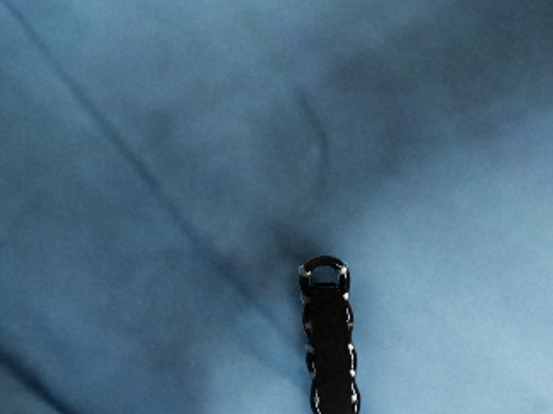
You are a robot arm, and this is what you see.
Prompt: Tell me the distance from the viewpoint to the point at [342, 99].
Response: 19.0 centimetres

Prompt: Tell me the distance from the viewpoint to the point at [308, 368].
Response: 19.9 centimetres

Prompt: Tell me the distance from the viewpoint to the black hair barrette at [335, 380].
Response: 19.6 centimetres

Prompt: Tell me the distance from the viewpoint to the point at [453, 351].
Response: 20.2 centimetres

Prompt: Tell me the distance from the viewpoint to the point at [89, 92].
Response: 18.3 centimetres

Prompt: Tell me the distance from the viewpoint to the point at [463, 379].
Response: 20.3 centimetres

